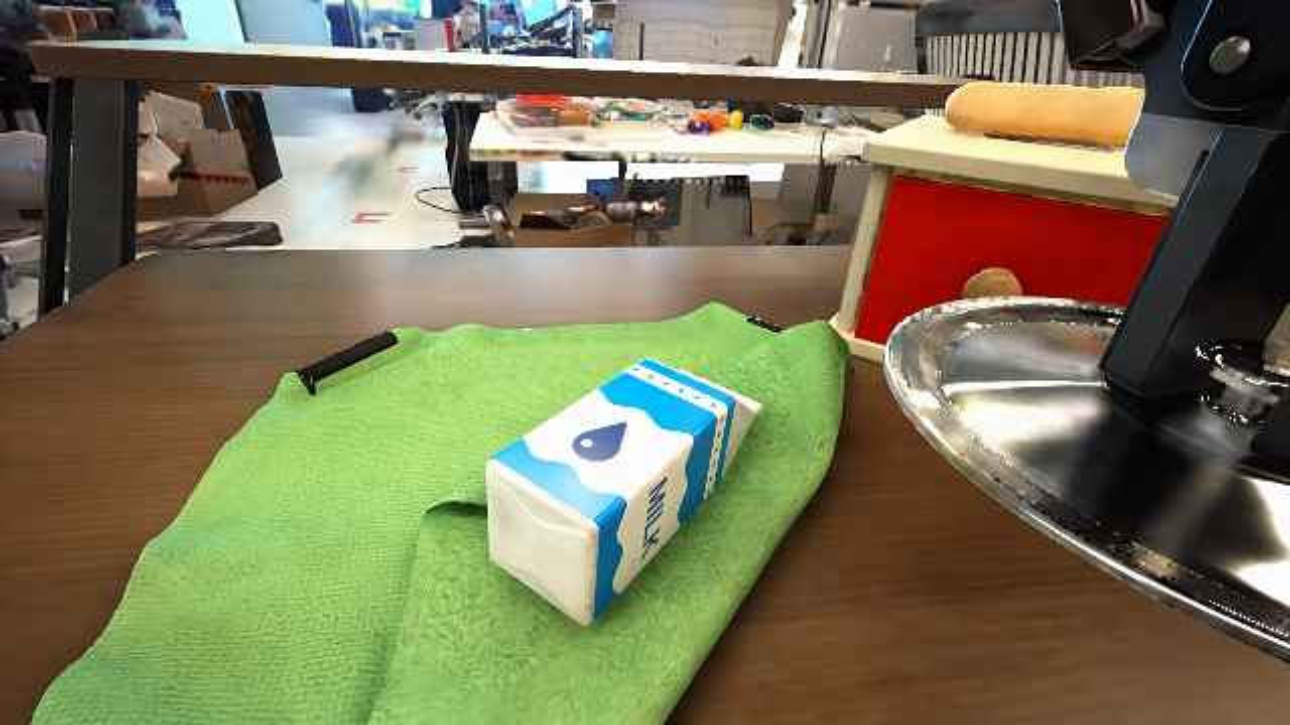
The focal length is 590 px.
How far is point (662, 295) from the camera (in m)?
0.38
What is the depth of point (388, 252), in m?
0.43
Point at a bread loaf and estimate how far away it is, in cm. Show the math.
Position in the image: (962, 109)
Opposite edges: (1043, 136), (1045, 85)
Size in pixels = √((1045 - 1043)² + (136 - 85)²) = 51 px
Actual size ≈ 2.5 cm
Distance = focal length × actual size / size in pixels = 590 × 2.5 / 51 = 28.9 cm
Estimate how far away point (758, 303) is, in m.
0.38
